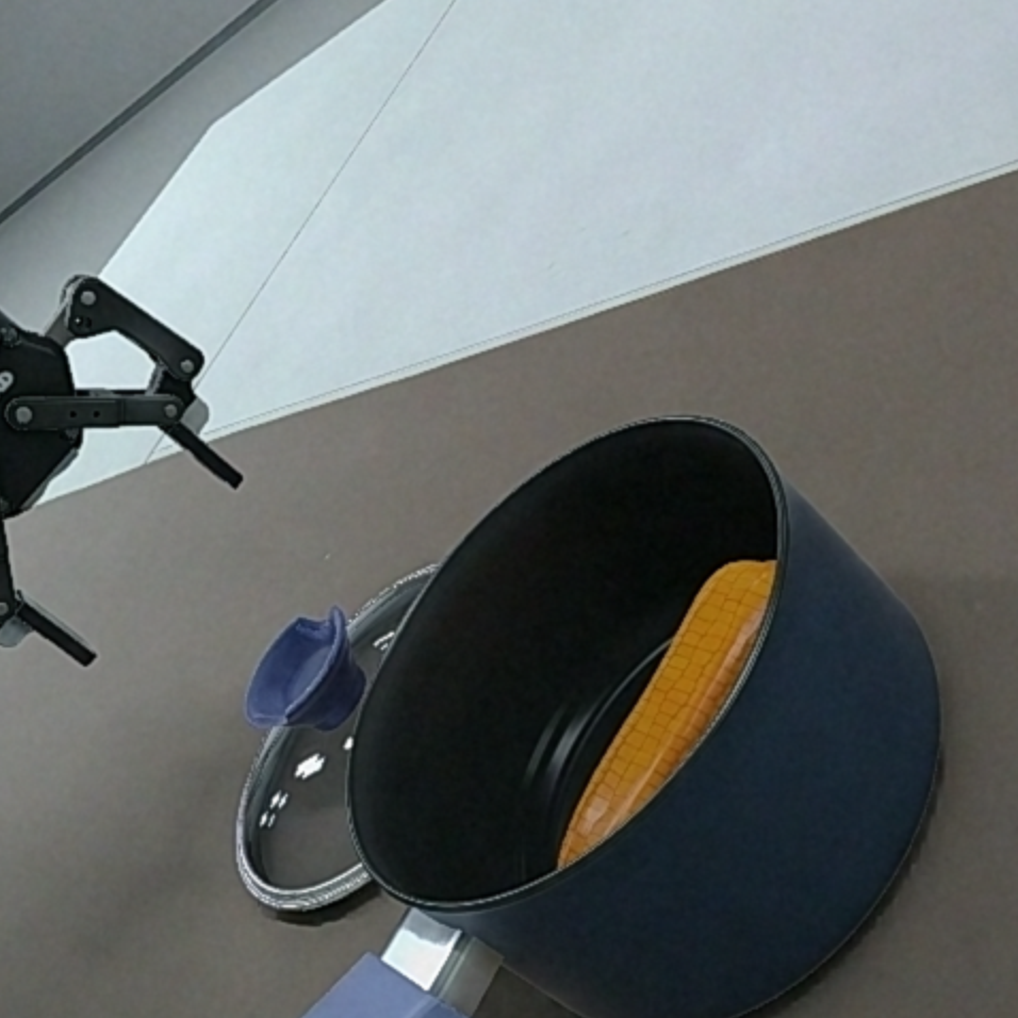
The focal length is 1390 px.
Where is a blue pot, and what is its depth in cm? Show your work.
Location: (437, 827)
Edge pixels: (351, 735), (860, 925)
Span in the image = √((860 − 351)² + (925 − 735)²) = 543 px
Physical span ≈ 17.0 cm
Depth = focal length × physical span ÷ span in the image = 1390 × 17.0 ÷ 543 = 43.5 cm
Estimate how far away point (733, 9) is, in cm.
88.7
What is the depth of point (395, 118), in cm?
135.4
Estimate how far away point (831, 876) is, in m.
0.359
